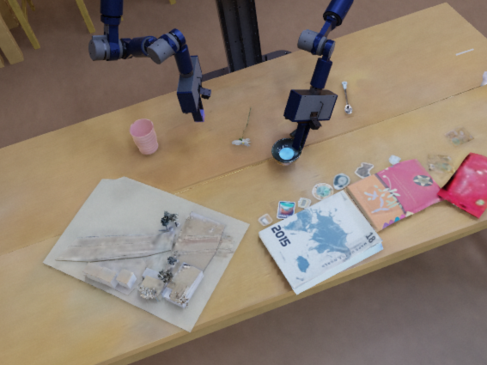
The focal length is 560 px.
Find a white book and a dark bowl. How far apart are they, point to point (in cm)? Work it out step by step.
White book: at (330, 234), depth ≈ 156.0 cm
Dark bowl: at (282, 155), depth ≈ 171.6 cm
Difference in the image plane ≈ 25.5 cm
Depth difference = 171.6 − 156.0 = 15.6 cm
Distance = √(difference in the image plane² + depth difference²) = √(25.5² + 15.6²) = 29.9 cm
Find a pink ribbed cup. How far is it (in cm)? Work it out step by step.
Pixel: (143, 142)
Opposite edges: (138, 119), (150, 154)
Size in pixels = √((150 − 138)² + (154 − 119)²) = 37 px
True size ≈ 12.0 cm
Distance from the camera = focal length × true size / size in pixels = 560 × 12.0 / 37 = 181.6 cm
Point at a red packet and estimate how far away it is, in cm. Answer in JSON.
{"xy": [478, 193], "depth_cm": 160.3}
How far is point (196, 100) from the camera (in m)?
1.633
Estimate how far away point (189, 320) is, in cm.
148.7
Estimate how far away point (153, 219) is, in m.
1.689
